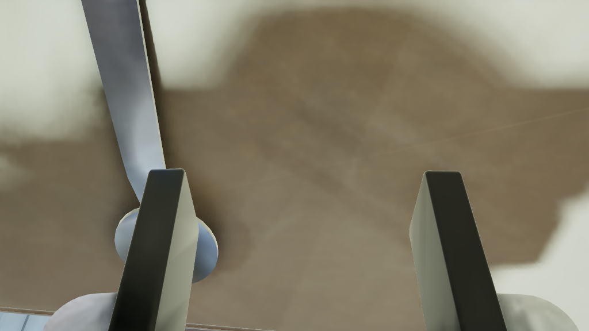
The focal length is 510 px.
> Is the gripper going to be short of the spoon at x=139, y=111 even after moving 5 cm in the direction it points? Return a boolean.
false
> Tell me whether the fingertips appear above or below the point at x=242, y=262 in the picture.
In the picture, the fingertips are above the point at x=242, y=262.
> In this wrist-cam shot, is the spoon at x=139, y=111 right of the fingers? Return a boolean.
false
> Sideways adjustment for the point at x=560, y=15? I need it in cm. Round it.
6 cm to the right, approximately.
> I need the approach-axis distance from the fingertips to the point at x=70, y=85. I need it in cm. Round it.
About 4 cm, forward only.
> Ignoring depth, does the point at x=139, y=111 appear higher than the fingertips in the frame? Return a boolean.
True.
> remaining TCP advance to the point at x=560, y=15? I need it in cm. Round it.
That'd be 4 cm.
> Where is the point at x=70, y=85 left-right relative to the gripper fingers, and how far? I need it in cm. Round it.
That's 6 cm to the left.
